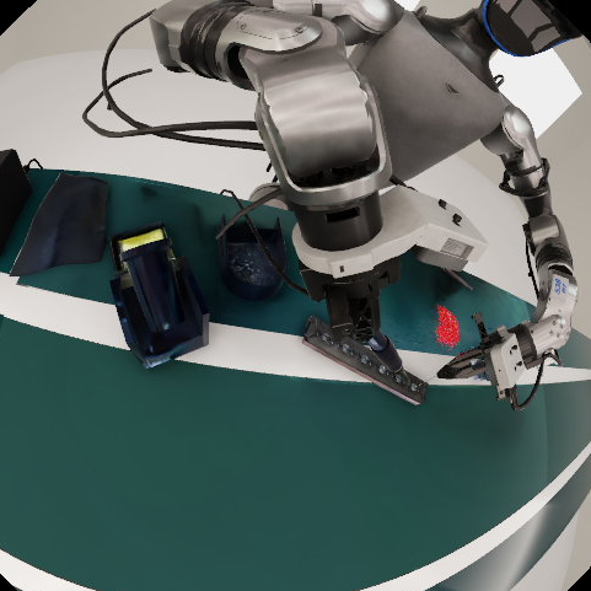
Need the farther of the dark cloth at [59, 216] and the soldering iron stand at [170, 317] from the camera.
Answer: the dark cloth
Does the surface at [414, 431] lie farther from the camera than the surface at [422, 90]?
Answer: yep
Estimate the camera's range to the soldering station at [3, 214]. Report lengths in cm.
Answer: ~20.6 cm
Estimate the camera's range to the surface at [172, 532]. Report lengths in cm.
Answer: ~18.3 cm
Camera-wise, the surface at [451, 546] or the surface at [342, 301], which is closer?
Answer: the surface at [342, 301]
